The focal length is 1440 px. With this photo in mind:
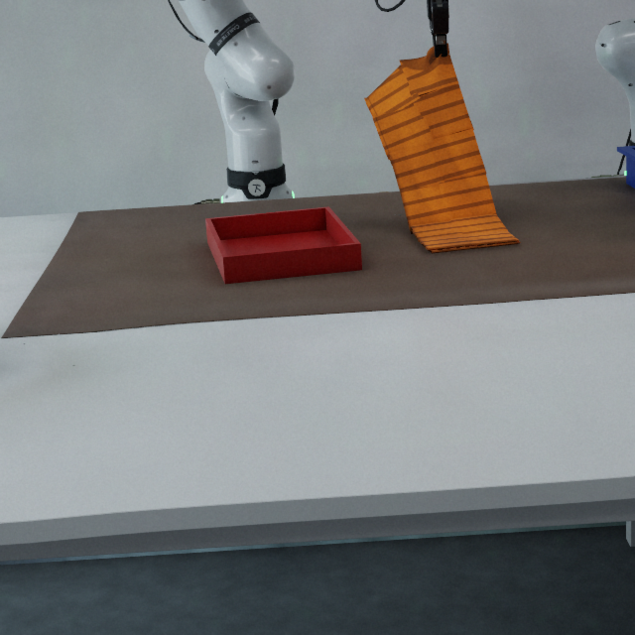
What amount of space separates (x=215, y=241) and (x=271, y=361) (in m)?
0.509

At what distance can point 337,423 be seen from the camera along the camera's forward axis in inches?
63.74

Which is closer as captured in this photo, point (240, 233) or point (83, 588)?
point (240, 233)

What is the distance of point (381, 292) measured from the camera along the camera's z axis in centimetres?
212.5

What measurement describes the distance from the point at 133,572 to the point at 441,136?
1132 millimetres

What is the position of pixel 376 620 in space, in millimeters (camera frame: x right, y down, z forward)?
(111, 570, 2707)

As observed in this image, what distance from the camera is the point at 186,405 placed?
170.6cm

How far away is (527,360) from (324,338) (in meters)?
0.286

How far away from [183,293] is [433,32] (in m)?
0.643

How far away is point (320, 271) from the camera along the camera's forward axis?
223.8 cm

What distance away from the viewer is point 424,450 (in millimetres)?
1526

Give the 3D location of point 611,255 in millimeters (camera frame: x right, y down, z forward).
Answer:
(459, -97, 2246)

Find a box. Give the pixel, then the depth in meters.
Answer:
(258, 242), 2.445 meters

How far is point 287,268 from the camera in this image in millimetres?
2227

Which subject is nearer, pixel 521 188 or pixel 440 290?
pixel 440 290

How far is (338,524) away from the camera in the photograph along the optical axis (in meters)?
1.485

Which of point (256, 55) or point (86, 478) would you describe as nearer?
point (86, 478)

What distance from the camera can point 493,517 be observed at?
1486 mm
